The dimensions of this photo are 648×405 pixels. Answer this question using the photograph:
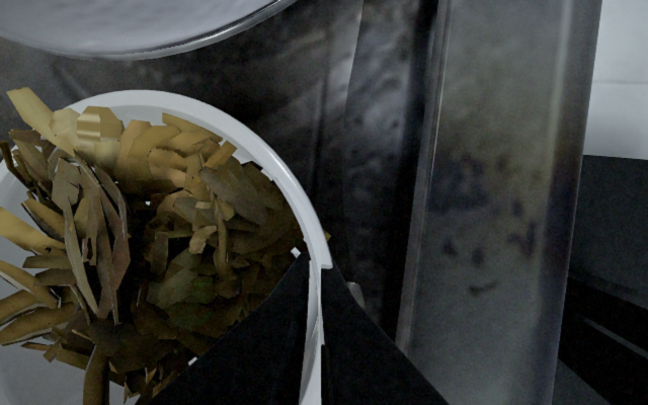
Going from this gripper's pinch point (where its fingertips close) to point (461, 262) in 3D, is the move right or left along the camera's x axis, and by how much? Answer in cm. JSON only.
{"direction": "right", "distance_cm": 6.5}

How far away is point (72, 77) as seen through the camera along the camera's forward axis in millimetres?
228

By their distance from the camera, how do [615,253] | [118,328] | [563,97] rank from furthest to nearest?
1. [615,253]
2. [563,97]
3. [118,328]

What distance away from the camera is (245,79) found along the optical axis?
20.1 cm

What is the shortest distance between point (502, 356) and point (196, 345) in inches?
5.13

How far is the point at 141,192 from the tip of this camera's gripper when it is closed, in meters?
0.074

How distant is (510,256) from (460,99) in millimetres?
74

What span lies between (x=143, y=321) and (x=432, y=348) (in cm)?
12.1

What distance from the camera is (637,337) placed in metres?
0.386

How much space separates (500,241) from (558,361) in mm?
671

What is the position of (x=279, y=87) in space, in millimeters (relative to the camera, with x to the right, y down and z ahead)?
(-29, -75, 197)

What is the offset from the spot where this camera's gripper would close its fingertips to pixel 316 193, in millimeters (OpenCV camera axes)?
(-2, -29, 82)

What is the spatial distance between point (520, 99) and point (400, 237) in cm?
9.0

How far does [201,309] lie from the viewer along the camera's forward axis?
120mm

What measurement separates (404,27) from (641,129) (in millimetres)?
991

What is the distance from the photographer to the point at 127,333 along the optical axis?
4.00 inches

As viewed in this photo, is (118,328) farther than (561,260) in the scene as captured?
No

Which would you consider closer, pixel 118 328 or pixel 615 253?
pixel 118 328

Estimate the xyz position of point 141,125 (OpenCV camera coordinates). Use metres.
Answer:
(-0.066, -0.028, 0.109)

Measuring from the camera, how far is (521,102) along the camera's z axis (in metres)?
0.136

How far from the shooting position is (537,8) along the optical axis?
136 millimetres

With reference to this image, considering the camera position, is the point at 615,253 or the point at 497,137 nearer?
the point at 497,137

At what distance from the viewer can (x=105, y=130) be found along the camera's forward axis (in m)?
0.104

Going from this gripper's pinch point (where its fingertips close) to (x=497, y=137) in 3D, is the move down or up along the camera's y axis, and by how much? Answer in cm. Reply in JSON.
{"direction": "up", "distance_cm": 5.3}

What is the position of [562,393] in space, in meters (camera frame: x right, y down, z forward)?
(0.470, 0.377, 0.599)

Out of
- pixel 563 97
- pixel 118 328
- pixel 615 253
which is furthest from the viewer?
pixel 615 253

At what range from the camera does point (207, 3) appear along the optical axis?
162mm
